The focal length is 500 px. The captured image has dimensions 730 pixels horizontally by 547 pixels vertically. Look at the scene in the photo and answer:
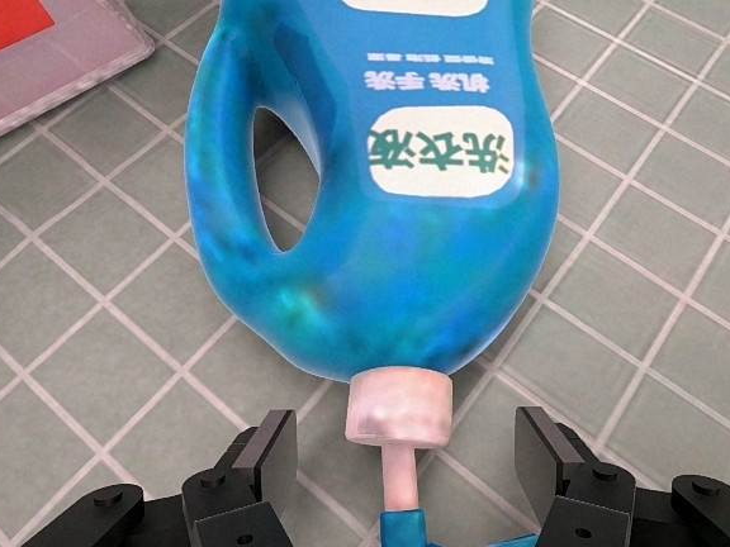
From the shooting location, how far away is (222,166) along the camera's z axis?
0.174 metres

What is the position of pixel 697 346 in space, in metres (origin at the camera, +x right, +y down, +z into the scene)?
(0.135, 0.030, 0.191)

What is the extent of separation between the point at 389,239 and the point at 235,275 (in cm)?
5.1

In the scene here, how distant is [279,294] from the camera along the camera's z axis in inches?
5.76

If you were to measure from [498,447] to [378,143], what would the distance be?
0.118 m

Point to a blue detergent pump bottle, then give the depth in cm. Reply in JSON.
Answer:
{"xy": [399, 198], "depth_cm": 14.3}

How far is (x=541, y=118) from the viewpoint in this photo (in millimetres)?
154

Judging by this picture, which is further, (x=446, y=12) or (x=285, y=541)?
(x=446, y=12)

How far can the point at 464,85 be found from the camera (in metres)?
0.155

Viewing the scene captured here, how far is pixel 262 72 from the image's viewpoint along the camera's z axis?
0.204m

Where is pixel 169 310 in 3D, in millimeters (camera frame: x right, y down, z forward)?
(-79, 15, 210)

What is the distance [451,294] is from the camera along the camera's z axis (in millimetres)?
137

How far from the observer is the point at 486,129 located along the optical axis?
0.148 meters

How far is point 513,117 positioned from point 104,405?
0.591 ft

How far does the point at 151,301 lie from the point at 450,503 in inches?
5.60

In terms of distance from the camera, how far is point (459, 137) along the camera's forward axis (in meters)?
0.147

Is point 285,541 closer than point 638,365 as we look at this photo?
Yes
